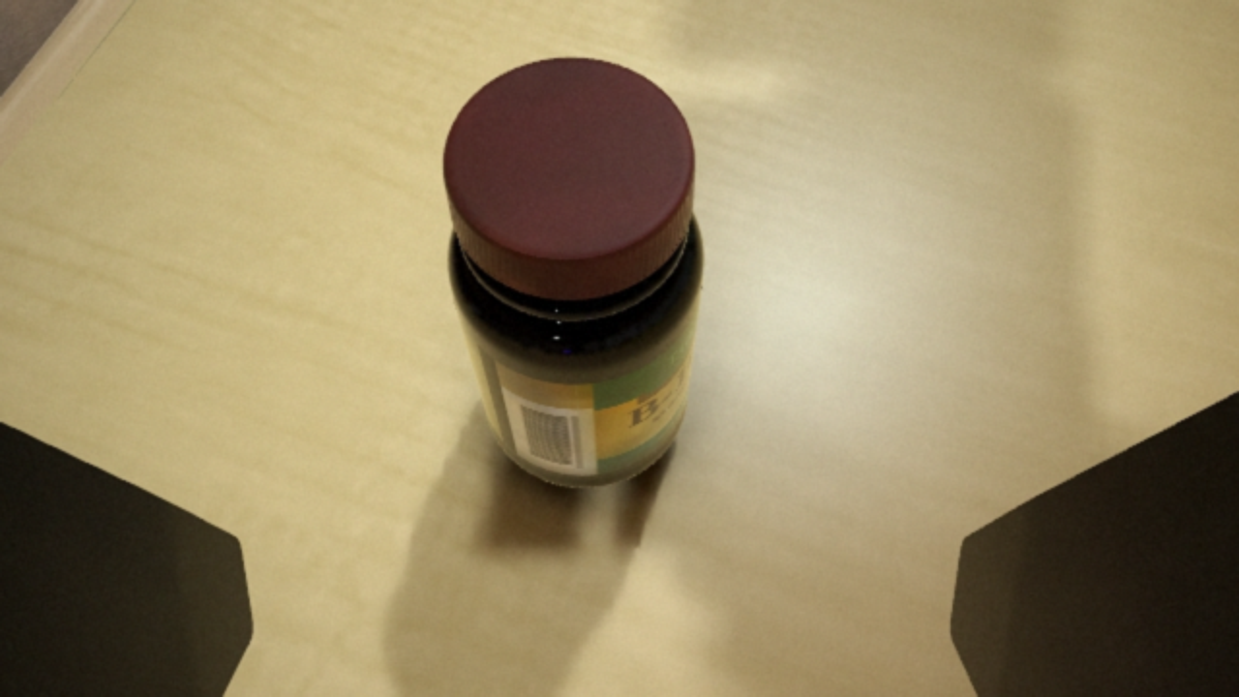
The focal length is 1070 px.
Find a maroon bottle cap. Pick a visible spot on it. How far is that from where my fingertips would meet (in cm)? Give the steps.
Where the fingertips would meet: at (601, 581), depth ~ 10.8 cm
Maroon bottle cap: at (601, 132), depth ~ 17.0 cm
Forward = object depth - fingertip depth = 17.0 - 10.8 = 6.2 cm
Right of the fingertips ~ -0.1 cm
Down from the fingertips ~ -5.8 cm
Distance = sqrt(forward**2 + right**2 + down**2) = sqrt(6.2**2 + (-0.1)**2 + (-5.8)**2) = 8.5 cm
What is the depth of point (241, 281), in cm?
26.7
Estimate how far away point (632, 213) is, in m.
0.163
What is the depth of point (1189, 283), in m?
0.266
